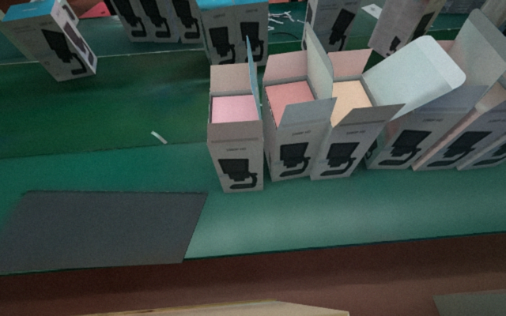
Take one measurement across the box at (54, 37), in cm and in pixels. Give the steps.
Actual span ~ 18.3 cm
Endpoints: (34, 56), (72, 22)
Span in pixels = sqrt((72 - 34)**2 + (56 - 22)**2) = 51 px
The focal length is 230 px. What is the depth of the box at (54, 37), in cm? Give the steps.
Distance from the camera = focal length * actual span / span in pixels = 230 * 18.3 / 51 = 82.5 cm
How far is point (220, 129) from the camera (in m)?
0.398
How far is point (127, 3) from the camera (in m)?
0.916
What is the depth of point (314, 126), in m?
0.463
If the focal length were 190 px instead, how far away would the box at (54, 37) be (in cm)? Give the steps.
Distance from the camera = focal length * actual span / span in pixels = 190 * 18.3 / 51 = 68.2 cm
